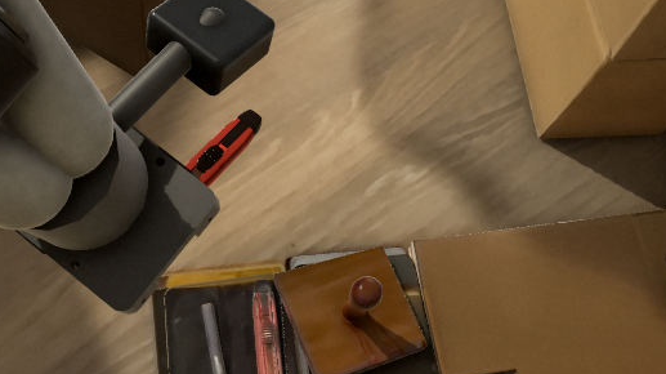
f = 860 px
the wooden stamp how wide 84 millimeters, roughly.
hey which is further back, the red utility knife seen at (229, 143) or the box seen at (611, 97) The box, it's more distant.
